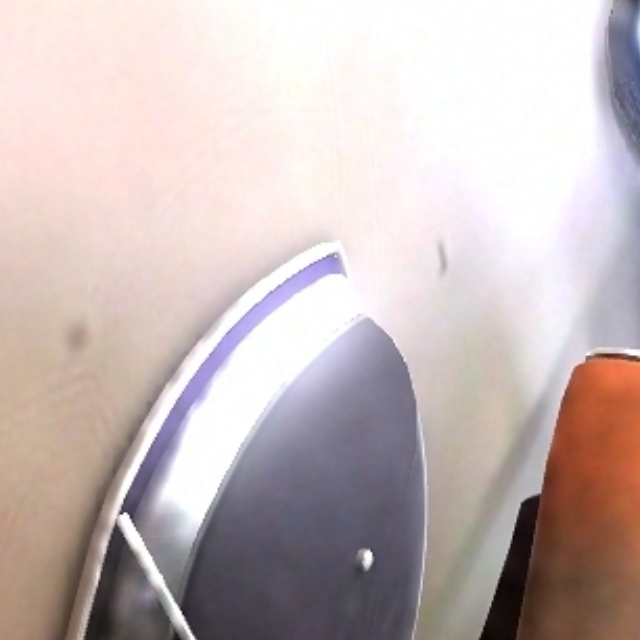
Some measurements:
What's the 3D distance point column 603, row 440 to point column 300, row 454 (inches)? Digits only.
3.4
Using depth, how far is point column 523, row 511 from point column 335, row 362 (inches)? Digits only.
3.0
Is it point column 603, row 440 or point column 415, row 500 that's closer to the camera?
point column 603, row 440
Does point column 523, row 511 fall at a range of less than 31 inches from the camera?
yes
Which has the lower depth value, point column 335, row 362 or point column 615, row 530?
point column 615, row 530
